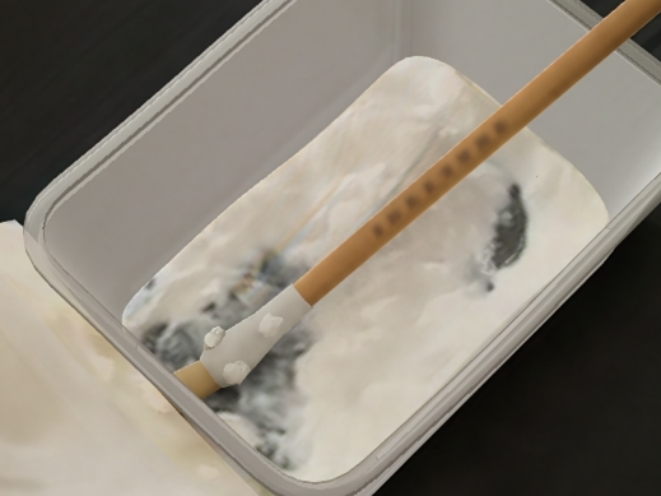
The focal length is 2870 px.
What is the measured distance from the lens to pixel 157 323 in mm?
798

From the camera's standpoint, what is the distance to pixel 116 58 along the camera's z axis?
2.776 ft

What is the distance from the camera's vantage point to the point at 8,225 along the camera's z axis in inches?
31.12

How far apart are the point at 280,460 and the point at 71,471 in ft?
0.228

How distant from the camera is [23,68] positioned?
845 mm

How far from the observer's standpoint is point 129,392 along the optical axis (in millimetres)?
759

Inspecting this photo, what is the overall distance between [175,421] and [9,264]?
64 mm

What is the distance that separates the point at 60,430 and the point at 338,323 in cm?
9.5

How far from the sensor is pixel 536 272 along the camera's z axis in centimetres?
80.3

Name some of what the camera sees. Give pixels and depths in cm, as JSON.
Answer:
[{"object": "brush", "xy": [643, 5], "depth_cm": 77.3}]

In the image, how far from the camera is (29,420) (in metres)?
0.732

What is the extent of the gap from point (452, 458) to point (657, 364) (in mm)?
64

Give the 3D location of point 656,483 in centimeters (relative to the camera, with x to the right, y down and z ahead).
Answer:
(8.8, 6.4, 77.7)

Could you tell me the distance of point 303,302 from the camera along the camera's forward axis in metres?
0.782

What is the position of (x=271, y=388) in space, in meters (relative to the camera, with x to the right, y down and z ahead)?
(-0.016, 0.038, 0.787)
